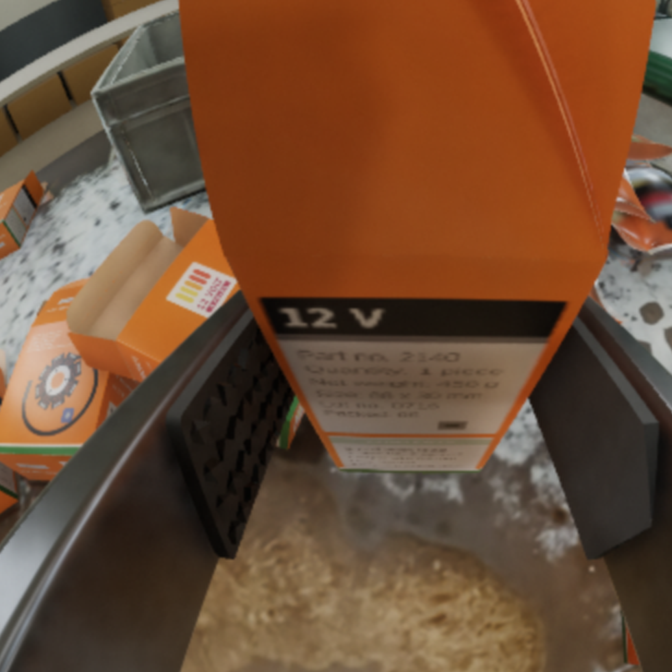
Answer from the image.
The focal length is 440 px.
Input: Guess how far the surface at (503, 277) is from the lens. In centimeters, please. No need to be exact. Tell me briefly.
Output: In camera coordinates, the surface at (503, 277) has a depth of 5 cm.
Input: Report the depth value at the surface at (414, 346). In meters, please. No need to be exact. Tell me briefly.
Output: In camera coordinates, the surface at (414, 346) has a depth of 0.07 m.
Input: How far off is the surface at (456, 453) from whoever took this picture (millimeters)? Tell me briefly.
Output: The range from the camera to the surface at (456, 453) is 114 mm.
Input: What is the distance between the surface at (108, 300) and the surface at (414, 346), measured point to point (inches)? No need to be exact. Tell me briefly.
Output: The distance of the surface at (108, 300) from the surface at (414, 346) is about 11 in.
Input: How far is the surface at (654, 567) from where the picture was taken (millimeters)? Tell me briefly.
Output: The surface at (654, 567) has a depth from the camera of 34 mm.
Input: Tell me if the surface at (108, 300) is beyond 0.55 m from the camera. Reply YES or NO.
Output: NO
